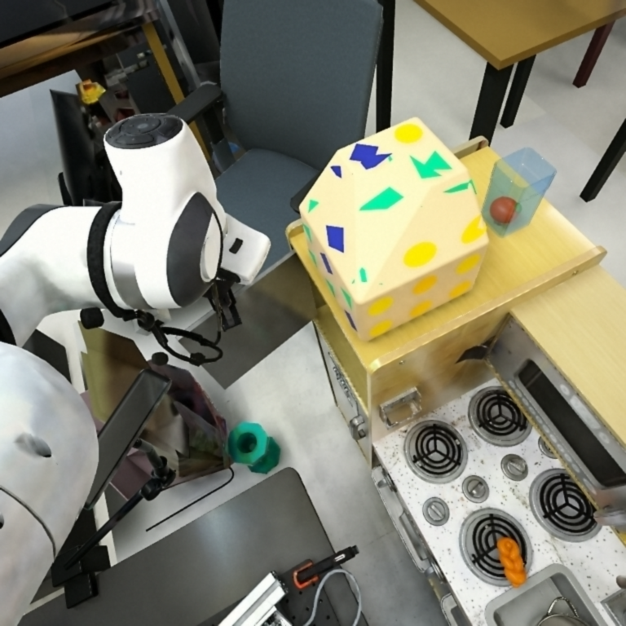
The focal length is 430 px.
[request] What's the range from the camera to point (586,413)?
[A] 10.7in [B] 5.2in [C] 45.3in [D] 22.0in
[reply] [D] 22.0in
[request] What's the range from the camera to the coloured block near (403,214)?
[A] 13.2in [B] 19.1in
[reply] [B] 19.1in
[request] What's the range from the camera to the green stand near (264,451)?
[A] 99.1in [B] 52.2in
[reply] [B] 52.2in
